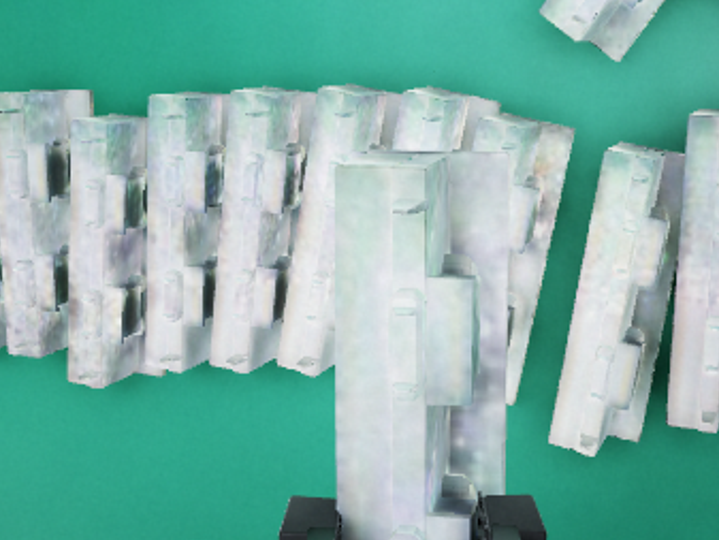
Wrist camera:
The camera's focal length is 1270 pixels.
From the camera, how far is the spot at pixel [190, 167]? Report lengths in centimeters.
39.4 cm
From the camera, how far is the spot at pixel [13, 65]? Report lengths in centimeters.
44.2 cm
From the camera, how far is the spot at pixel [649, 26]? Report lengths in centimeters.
36.3 cm
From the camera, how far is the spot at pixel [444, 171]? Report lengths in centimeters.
19.8 cm
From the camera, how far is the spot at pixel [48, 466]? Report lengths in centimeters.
46.5 cm
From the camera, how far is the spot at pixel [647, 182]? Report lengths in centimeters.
34.4 cm
